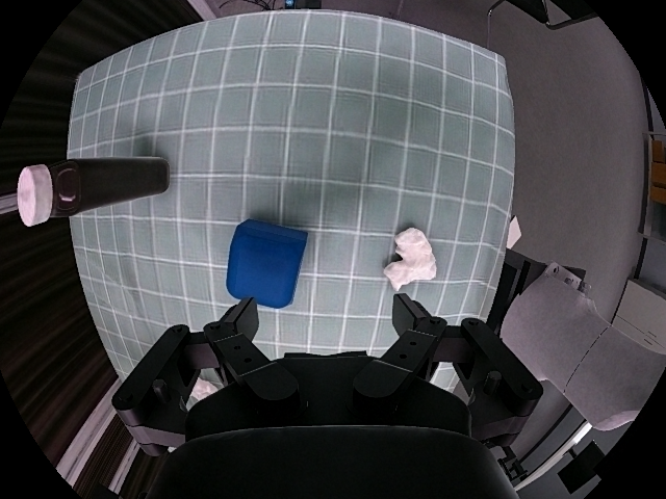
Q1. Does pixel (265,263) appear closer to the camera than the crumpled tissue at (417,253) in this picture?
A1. yes

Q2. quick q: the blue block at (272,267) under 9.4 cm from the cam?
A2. no

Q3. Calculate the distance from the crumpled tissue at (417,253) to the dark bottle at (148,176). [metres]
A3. approximately 0.272 m

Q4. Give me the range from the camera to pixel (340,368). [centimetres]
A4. approximately 7.5 cm

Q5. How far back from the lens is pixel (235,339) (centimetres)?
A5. approximately 8.1 cm

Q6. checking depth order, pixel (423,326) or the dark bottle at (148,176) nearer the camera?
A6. pixel (423,326)

